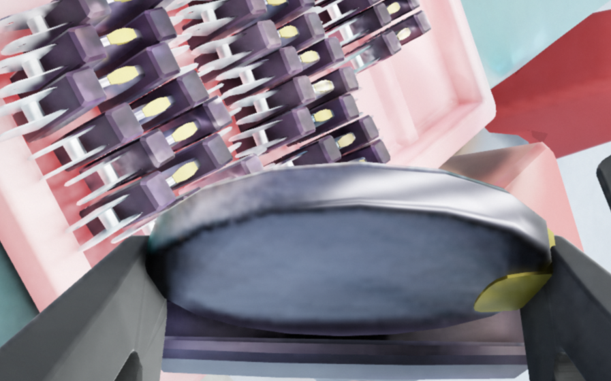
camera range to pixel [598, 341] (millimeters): 70
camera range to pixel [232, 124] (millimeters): 452
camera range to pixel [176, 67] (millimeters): 338
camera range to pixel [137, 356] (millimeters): 83
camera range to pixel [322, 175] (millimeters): 69
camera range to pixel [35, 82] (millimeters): 310
